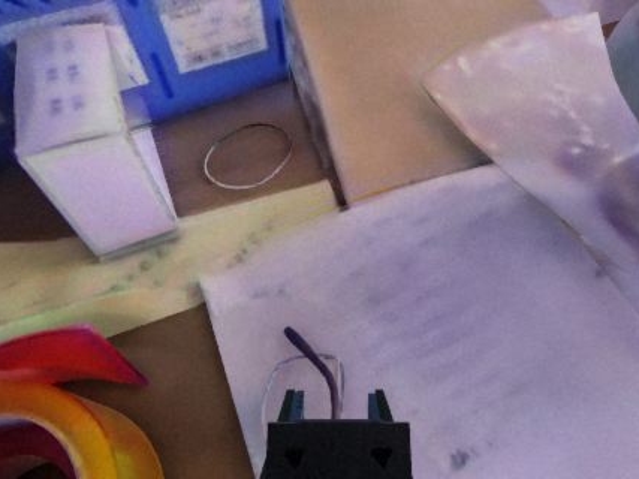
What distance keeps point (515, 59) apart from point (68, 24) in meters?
0.30

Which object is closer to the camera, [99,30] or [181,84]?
[99,30]

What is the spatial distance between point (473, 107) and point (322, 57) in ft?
0.46

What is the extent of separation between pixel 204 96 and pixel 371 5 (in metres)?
0.19

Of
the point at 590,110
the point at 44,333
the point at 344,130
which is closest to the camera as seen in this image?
the point at 44,333

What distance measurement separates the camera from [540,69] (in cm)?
29.5

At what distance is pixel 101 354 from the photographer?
20.0cm

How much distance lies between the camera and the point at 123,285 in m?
0.26

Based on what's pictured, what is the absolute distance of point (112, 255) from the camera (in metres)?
0.27

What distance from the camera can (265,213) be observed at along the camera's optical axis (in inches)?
11.12

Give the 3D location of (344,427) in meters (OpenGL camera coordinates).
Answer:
(0.005, -0.036, -0.080)

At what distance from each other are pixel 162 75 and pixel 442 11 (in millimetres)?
261

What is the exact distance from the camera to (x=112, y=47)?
27.7 centimetres

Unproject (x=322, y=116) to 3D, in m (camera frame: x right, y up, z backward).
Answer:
(0.003, 0.095, -0.324)

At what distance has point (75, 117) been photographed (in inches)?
8.39

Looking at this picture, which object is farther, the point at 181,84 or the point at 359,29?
the point at 359,29

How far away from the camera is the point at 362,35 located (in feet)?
1.23
